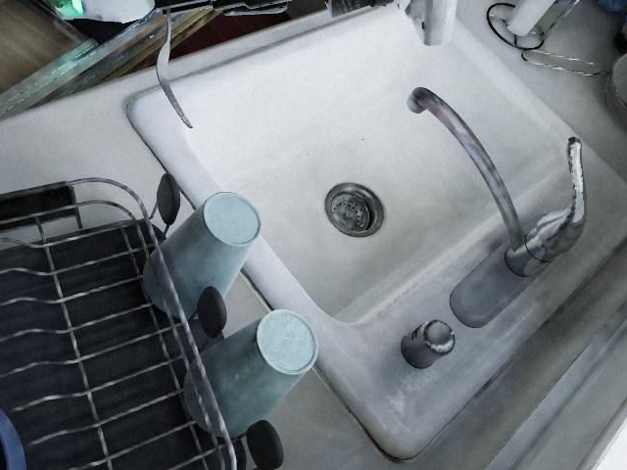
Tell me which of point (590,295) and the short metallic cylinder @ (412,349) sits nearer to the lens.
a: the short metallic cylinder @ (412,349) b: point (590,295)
a
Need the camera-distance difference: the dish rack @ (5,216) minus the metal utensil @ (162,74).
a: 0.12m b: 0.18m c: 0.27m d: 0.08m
d
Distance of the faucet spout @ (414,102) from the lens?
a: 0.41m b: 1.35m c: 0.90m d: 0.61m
d
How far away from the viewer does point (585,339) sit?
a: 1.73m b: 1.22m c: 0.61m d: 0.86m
c
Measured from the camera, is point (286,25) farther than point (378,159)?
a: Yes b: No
b
